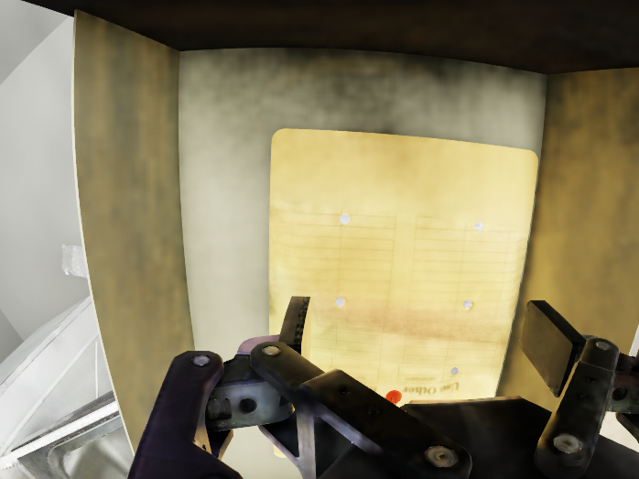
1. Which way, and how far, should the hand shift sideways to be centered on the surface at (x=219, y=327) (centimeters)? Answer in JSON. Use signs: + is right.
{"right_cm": -15.0}
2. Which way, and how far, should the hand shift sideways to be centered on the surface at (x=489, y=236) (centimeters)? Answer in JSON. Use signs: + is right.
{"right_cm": 10.5}
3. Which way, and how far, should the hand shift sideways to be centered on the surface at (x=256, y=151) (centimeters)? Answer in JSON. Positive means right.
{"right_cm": -10.2}
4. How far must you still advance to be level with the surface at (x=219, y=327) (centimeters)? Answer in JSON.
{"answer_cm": 20.0}
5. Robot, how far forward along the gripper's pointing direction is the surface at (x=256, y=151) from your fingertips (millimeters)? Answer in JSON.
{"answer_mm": 201}
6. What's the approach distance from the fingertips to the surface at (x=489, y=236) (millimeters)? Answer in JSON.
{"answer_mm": 206}
